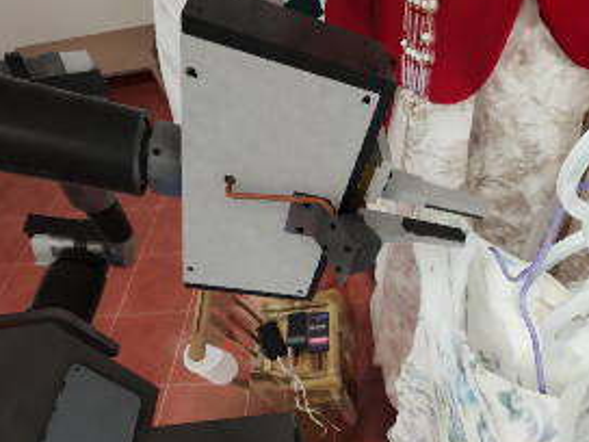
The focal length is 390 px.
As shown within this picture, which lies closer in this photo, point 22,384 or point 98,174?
point 98,174

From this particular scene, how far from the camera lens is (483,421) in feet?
0.84

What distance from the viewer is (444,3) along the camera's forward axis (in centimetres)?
45.5

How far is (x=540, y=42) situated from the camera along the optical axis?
1.440 ft

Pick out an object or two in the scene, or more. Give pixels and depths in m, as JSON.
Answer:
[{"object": "purple hanger", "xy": [531, 271], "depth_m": 0.233}]

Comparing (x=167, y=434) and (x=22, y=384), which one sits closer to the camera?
(x=22, y=384)

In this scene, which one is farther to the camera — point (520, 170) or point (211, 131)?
point (520, 170)

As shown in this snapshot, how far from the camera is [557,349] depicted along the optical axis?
238 millimetres

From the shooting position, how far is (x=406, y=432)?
0.86 metres

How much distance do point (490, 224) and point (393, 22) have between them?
1.045 feet

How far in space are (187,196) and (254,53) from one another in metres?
0.08

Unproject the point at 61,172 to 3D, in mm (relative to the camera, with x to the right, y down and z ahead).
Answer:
(-100, -17, 204)

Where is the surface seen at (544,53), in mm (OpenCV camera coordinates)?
(291, -188, 442)

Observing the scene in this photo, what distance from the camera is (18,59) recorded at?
1.672 ft

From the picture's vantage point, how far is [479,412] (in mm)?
262

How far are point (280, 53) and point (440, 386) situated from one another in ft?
1.11

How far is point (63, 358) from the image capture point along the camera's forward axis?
23.90 inches
